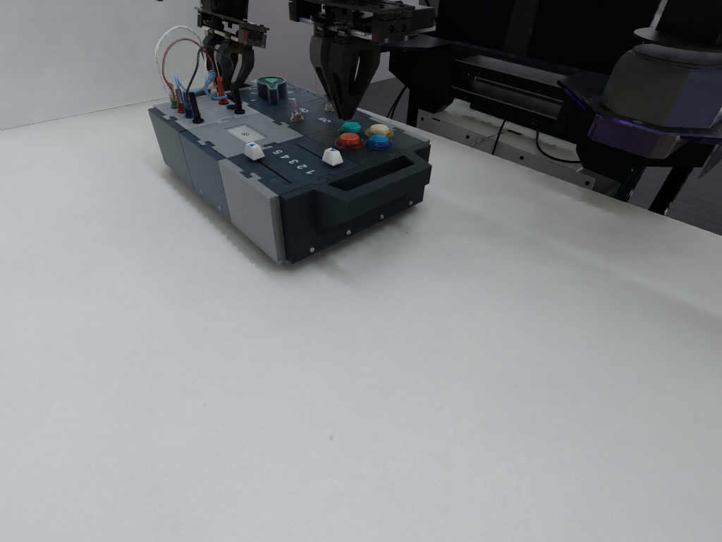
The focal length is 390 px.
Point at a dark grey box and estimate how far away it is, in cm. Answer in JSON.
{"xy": [323, 197], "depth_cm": 36.7}
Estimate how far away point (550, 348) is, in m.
0.343
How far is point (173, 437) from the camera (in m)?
0.273
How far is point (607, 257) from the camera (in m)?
0.445
